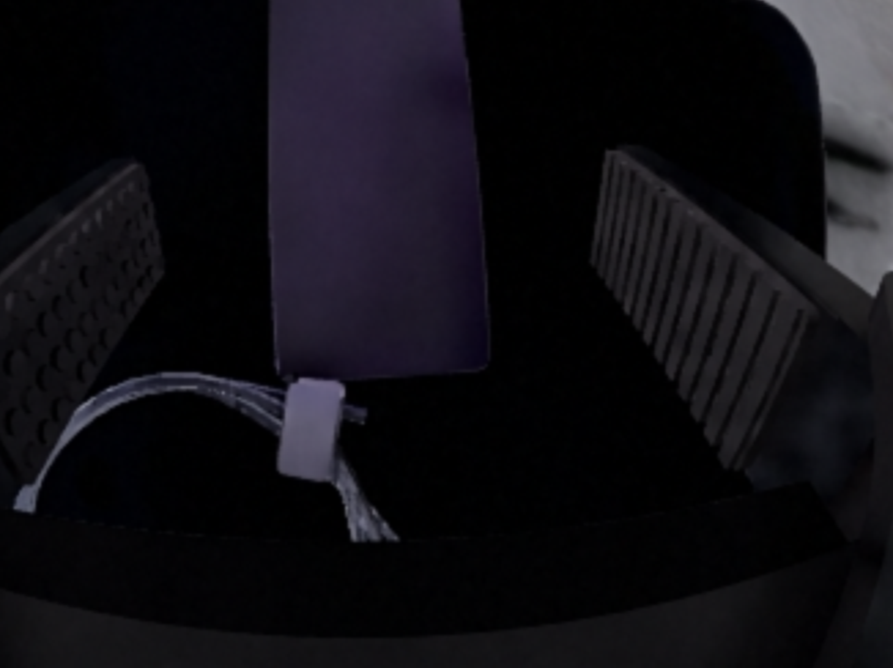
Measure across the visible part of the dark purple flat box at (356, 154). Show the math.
Real span ≈ 6.2 cm
Edge pixels: (268, 159), (475, 148)
Span in the image = √((475 − 268)² + (159 − 148)²) = 207 px
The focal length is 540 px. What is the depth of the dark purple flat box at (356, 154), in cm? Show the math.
Depth = focal length × real span / span in the image = 540 × 6.2 / 207 = 16.2 cm
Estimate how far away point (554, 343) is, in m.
0.165
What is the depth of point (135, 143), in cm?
16.8
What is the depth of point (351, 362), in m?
0.152
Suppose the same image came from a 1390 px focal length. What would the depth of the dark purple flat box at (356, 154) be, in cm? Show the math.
Depth = focal length × real span / span in the image = 1390 × 6.2 / 207 = 41.6 cm
